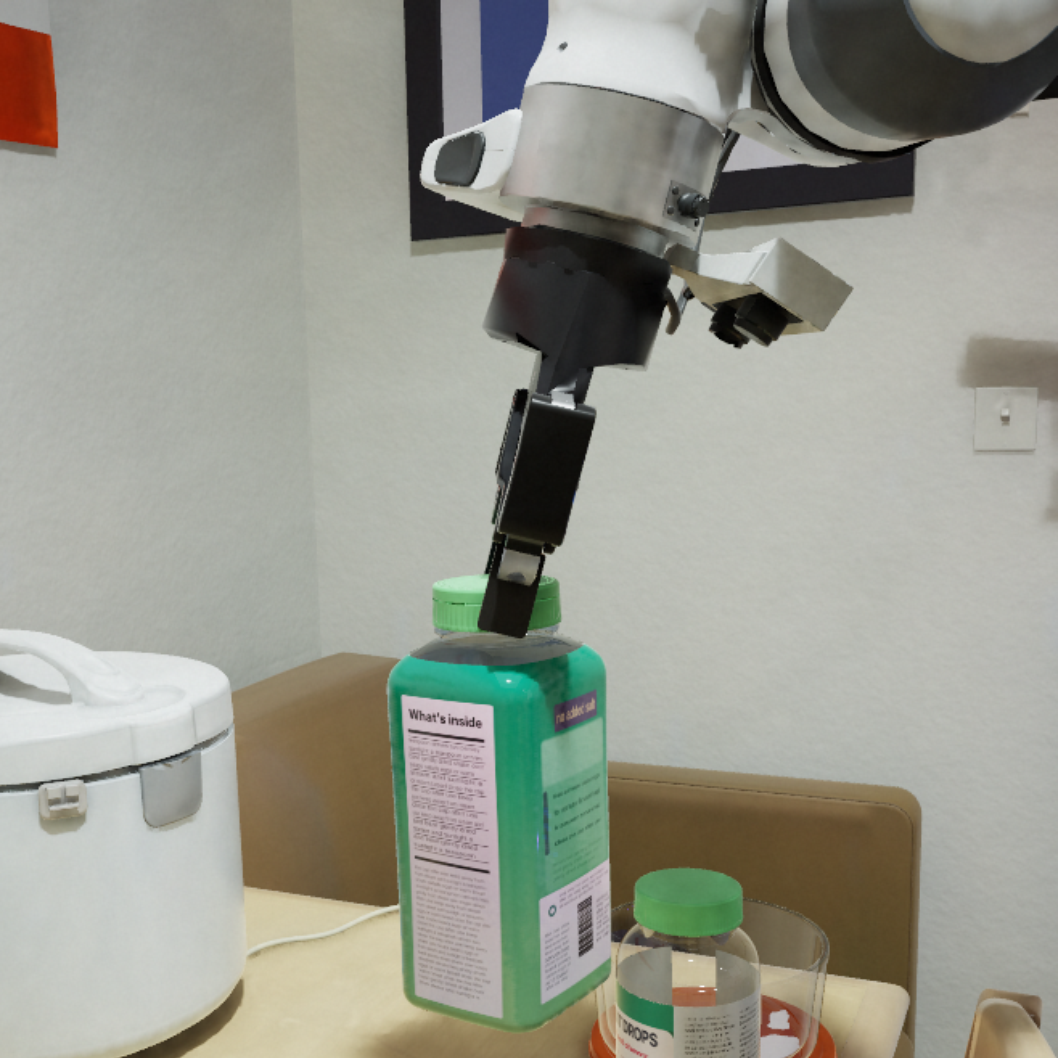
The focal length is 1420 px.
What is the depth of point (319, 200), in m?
1.961
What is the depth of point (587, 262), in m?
0.583
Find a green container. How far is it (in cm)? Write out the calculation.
Pixel: (542, 888)
Edge pixels: (395, 832), (608, 827)
Span in pixels = sqrt((608 - 395)**2 + (832 - 827)**2) = 213 px
Physical span ~ 10.0 cm
Depth = focal length * physical span / span in pixels = 1420 * 10.0 / 213 = 66.7 cm
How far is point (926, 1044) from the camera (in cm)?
178.5
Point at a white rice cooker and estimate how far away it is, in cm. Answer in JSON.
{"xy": [57, 928], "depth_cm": 86.4}
